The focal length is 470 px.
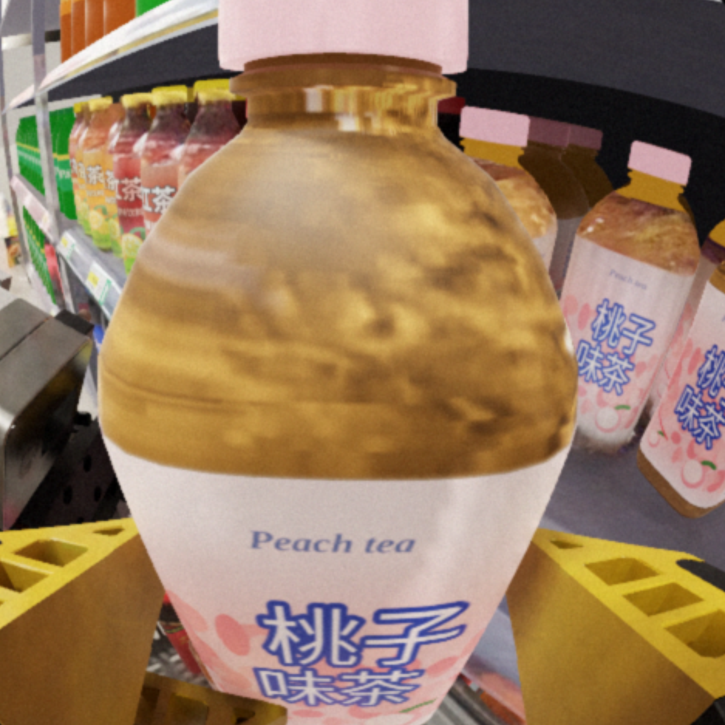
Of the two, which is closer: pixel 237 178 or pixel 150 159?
pixel 237 178

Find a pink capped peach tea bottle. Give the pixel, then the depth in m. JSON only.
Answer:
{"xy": [359, 398], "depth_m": 0.052}

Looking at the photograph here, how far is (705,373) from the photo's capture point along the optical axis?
23.2 centimetres

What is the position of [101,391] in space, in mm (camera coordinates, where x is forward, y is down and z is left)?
(59, 4, 37)

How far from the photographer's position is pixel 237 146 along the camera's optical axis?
0.060 m

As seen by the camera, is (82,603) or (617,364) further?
(617,364)

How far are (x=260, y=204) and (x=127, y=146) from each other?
19.04 inches

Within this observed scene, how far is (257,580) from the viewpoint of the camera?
6.7 cm

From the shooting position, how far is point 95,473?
14.4 centimetres

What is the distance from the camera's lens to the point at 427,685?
9.6cm

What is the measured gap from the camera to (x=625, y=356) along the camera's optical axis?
266 millimetres

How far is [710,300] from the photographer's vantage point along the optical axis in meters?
0.225

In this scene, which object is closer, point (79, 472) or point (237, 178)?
point (237, 178)

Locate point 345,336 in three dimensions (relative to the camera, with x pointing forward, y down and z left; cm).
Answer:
(5.1, -0.3, 0.2)

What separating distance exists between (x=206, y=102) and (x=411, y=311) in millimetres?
351

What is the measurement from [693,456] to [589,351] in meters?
0.100

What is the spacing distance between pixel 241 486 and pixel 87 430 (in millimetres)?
125

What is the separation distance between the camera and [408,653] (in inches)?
3.24
